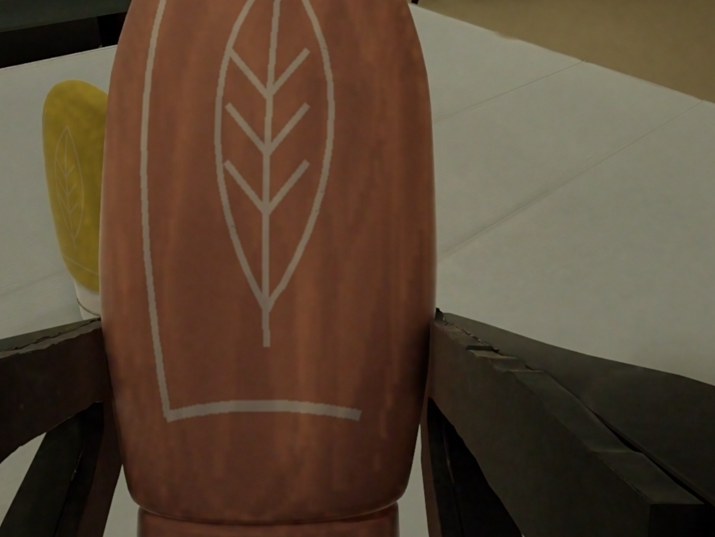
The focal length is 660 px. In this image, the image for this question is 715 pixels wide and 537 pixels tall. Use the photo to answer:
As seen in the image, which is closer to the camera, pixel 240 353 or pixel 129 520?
pixel 240 353

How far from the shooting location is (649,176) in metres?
0.406

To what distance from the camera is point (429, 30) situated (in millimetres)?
605

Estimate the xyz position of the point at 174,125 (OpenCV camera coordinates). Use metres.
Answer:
(-0.022, -0.017, 0.078)

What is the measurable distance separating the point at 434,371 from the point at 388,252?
0.016 metres

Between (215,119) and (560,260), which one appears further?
(560,260)

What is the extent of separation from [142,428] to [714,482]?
6.2cm

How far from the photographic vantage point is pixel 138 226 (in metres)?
0.077

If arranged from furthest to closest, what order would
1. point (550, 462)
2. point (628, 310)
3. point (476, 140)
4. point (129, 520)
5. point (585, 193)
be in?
point (476, 140)
point (585, 193)
point (628, 310)
point (129, 520)
point (550, 462)

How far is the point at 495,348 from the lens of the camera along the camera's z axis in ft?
0.205

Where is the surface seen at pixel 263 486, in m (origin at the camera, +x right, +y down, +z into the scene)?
(-0.010, 0.024, 0.074)

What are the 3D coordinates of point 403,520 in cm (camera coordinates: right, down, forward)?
(1.4, 7.8, 20.7)

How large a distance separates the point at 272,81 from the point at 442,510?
5.4 cm

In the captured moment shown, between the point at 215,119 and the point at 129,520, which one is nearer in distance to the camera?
the point at 215,119

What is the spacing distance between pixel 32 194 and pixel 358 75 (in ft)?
1.004

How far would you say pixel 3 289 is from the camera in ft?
0.905

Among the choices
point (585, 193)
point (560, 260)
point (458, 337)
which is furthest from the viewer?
point (585, 193)

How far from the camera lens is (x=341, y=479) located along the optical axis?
0.247ft

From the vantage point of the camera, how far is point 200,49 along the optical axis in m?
0.079

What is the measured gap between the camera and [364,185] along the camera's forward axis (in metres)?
0.078

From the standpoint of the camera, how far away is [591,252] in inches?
13.16

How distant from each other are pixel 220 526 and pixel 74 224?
18.2 centimetres

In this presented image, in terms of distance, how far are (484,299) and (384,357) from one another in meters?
0.227
